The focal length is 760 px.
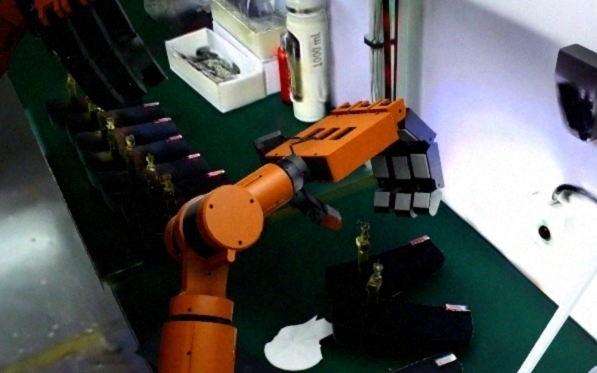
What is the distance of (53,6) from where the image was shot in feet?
3.503

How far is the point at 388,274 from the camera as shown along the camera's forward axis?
43.12 inches

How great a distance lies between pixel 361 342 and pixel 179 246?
34.9 cm

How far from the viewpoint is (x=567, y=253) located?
1028 millimetres

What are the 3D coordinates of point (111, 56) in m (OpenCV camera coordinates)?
(-0.262, -0.182, 1.074)

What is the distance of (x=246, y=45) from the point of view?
1.625 metres

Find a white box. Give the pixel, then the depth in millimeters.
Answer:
[250, 87], 1600 millimeters

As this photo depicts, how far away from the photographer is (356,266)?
43.23 inches

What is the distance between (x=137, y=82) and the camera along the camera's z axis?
1.126 meters

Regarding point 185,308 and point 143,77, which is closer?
point 185,308

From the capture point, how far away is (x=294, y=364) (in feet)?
3.405

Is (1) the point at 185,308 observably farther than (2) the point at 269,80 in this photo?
No

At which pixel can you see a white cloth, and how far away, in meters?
(302, 340), 1.067 meters

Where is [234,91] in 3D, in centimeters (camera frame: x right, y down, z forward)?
(-13.2, -19.7, 158.2)

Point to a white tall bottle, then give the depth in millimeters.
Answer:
[306,88], 1487 millimeters

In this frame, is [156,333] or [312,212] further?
[156,333]

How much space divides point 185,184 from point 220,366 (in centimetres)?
61.9

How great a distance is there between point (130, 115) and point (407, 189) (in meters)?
0.690

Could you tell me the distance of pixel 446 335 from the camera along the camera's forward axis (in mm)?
1008

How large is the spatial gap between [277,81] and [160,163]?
362 millimetres
